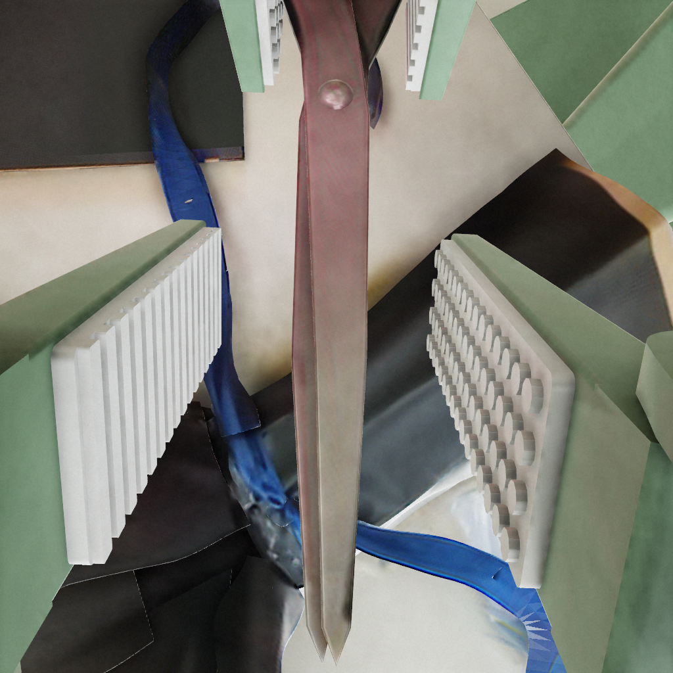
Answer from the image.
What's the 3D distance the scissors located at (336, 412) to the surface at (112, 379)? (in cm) Close to 5.5cm.
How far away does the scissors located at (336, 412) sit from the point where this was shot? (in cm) I'd say 11.4cm.
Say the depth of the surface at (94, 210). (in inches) Its depth is about 11.3in.
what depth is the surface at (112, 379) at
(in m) 0.064m, roughly.
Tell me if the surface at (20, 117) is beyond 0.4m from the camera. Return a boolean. False
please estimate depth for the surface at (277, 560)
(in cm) I'd say 22.1cm.
